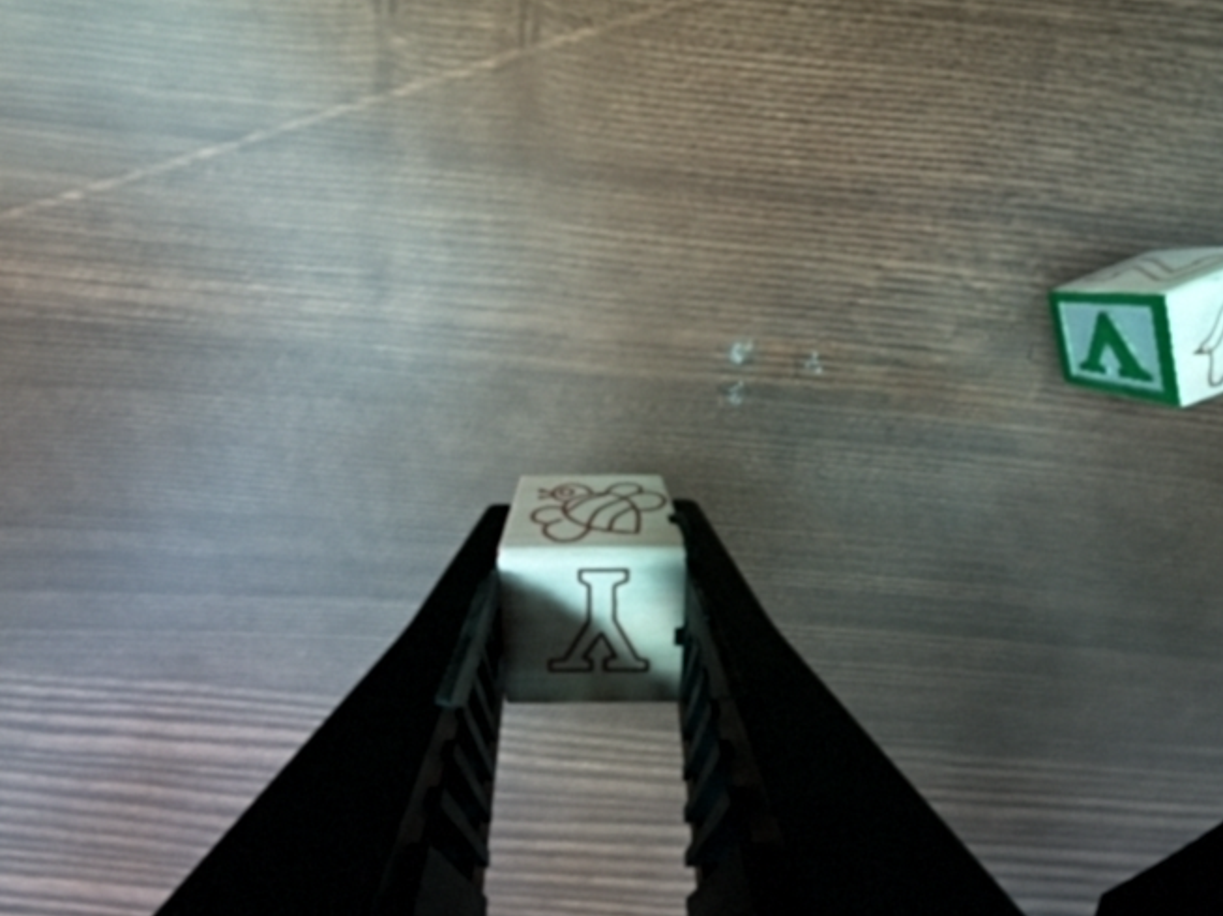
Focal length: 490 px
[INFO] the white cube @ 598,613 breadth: 29 mm
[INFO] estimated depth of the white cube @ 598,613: 78 mm
